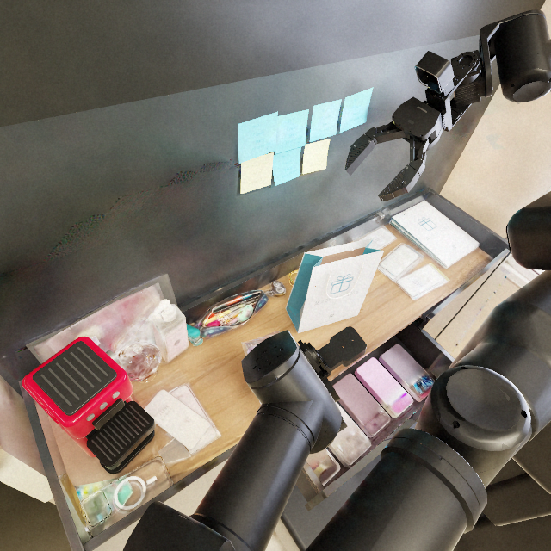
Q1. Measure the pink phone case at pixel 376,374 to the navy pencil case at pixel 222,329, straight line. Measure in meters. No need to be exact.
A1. Approximately 0.46 m

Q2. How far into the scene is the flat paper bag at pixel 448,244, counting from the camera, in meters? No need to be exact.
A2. Approximately 1.23 m

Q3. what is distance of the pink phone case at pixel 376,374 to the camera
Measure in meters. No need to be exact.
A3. Approximately 1.06 m

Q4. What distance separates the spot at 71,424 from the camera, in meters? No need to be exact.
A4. Approximately 0.52 m

